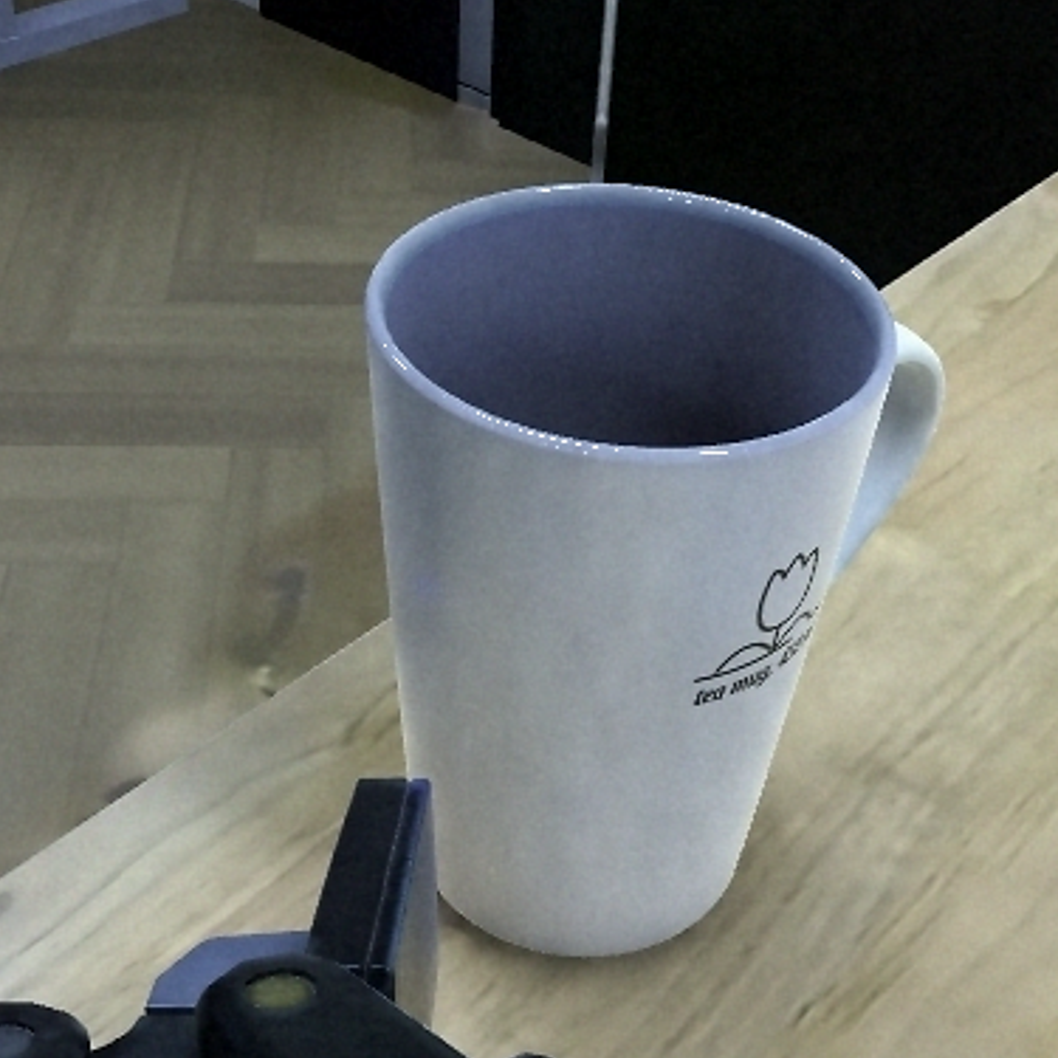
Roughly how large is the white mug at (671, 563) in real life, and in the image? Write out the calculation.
Actual size ≈ 13.8 cm
Edges: (640, 186), (701, 916)
Size in the image = √((701 - 640)² + (916 - 186)²) = 733 px
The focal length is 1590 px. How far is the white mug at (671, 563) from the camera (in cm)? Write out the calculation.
Depth = focal length · actual size / size in the image = 1590 · 13.8 / 733 = 29.9 cm
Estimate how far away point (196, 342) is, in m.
1.71
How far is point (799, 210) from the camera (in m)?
1.65
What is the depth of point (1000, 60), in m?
1.43
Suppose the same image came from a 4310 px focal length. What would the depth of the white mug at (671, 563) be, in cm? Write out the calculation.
Depth = focal length · actual size / size in the image = 4310 · 13.8 / 733 = 81.1 cm
